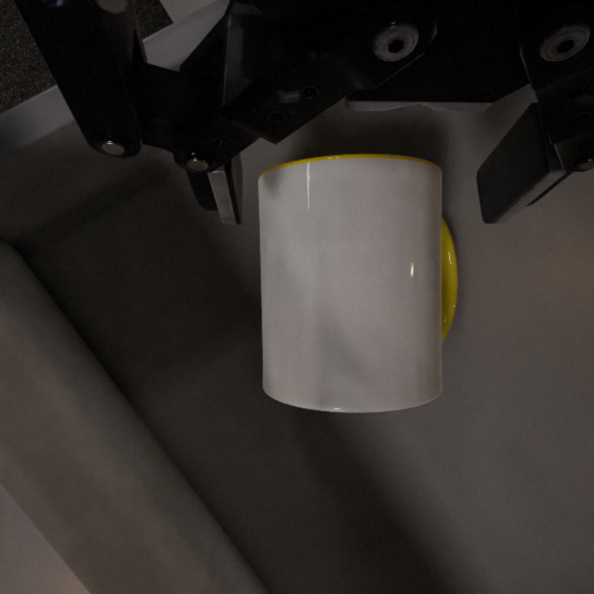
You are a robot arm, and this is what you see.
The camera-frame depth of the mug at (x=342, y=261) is 6 in.
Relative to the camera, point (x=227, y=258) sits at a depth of 9 in.
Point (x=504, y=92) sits 3 in from the camera.
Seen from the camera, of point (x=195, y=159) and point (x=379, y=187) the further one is point (x=379, y=187).
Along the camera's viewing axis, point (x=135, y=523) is 6 in out.
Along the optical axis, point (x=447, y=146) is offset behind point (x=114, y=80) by 7 in.
